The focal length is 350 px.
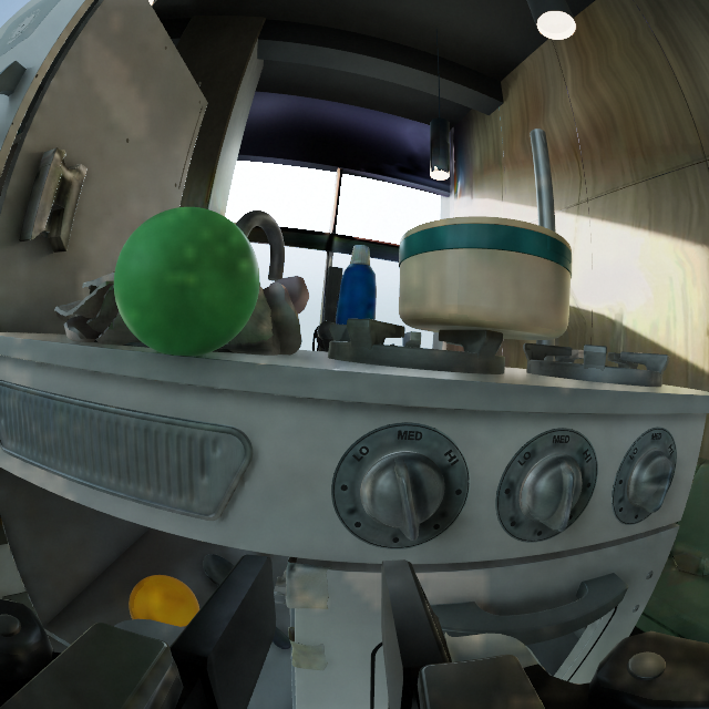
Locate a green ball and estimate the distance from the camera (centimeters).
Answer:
[192, 271], 10.8 centimeters

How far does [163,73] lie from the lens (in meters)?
0.280

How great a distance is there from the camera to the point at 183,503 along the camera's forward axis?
13.6cm

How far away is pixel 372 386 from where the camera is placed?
13.2 centimetres

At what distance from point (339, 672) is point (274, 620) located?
0.468 ft

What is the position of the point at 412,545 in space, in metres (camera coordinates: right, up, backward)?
(0.026, -0.086, -0.139)

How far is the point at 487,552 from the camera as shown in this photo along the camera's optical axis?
5.51 inches

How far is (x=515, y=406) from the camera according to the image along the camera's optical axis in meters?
0.133

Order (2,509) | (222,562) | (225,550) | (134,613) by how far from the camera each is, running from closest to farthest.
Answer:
(2,509)
(134,613)
(222,562)
(225,550)

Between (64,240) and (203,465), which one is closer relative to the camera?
(203,465)

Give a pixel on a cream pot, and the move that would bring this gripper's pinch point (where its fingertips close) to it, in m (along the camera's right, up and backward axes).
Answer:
(514, 257), offset (0.091, 0.106, -0.102)

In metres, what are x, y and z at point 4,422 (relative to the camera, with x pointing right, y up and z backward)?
(-0.215, -0.042, -0.133)

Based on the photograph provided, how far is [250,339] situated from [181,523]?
105mm

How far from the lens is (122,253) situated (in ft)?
0.356

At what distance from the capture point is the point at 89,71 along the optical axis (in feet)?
0.560

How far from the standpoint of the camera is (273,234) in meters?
0.413

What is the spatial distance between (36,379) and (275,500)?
15.0 centimetres

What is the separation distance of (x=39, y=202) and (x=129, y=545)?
39.3cm

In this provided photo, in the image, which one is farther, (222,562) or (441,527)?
(222,562)
